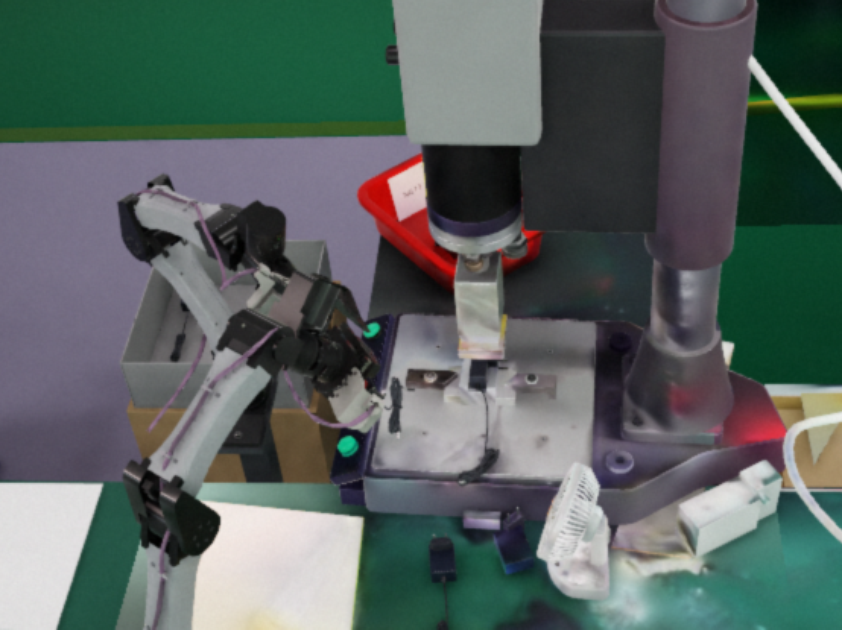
The small white fan at (576, 559) appears at a camera distance of 199 cm.
The span of the white oblong box at (731, 519) from edge to edge is 9 cm.
Lengthwise, the white oblong box at (731, 519) comes in at around 18 cm.
The red plastic basket at (403, 239) appears at a camera distance of 247 cm.
